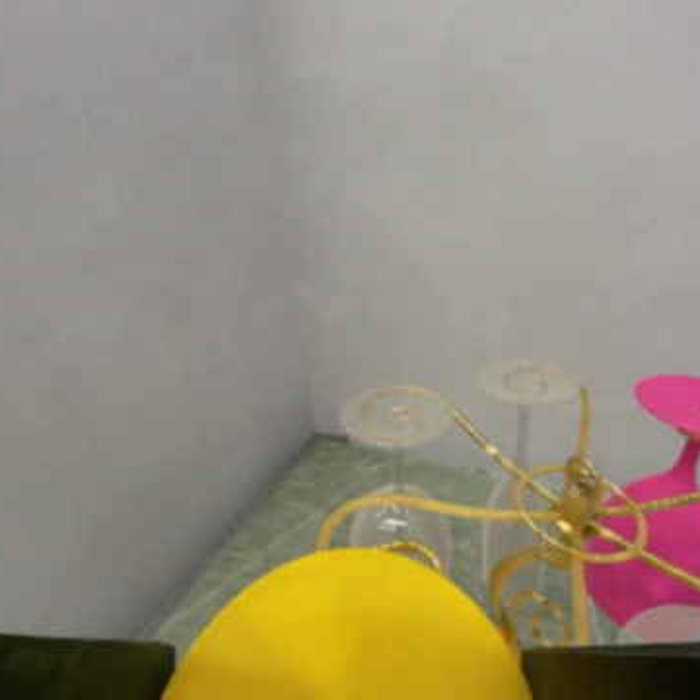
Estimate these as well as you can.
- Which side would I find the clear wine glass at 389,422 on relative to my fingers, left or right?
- Right
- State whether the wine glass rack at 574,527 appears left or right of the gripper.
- Right
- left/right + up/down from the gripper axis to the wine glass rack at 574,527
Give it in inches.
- 3.9 inches right, 1.2 inches down
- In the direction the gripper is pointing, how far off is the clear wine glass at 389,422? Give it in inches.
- Around 5.5 inches
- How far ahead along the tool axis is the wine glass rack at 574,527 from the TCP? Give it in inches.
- Around 3.8 inches
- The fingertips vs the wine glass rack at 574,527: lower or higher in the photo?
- Lower
